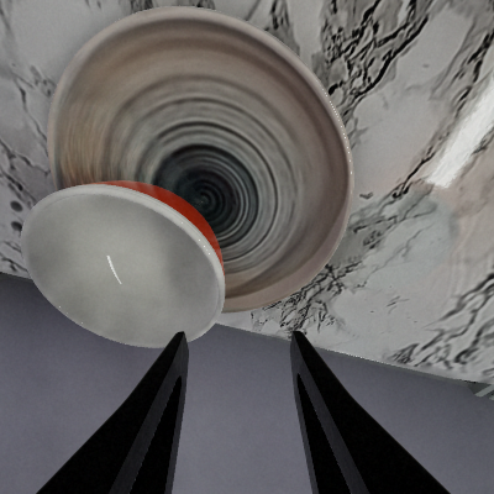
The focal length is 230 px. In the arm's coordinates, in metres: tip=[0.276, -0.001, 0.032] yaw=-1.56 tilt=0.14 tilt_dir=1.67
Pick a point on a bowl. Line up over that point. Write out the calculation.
Bowl: at (145, 294)
Going straight down, the gripper lands at: (254, 230)
Error right in the picture ≈ -0.087 m
Error up in the picture ≈ -0.048 m
Picture right, in the arm's axes = (cos(yaw), sin(yaw)) = (cos(-1.56), sin(-1.56)) = (0.011, -1.000)
Picture up, in the arm's axes = (-sin(yaw), cos(yaw)) = (1.000, 0.011)
Move = error right · picture right + error up · picture up = -0.087 · (0.011, -1.000) + (-0.048) · (1.000, 0.011) = (-0.049, 0.086) m
New position = tip + move = (0.276, -0.001) + (-0.049, 0.086) = (0.227, 0.085) m
Length of the move = √((-0.049)² + 0.086²) = 0.099 m
Lined up before moving (within 0.02 m)? 0.099 ≥ 0.02, so no
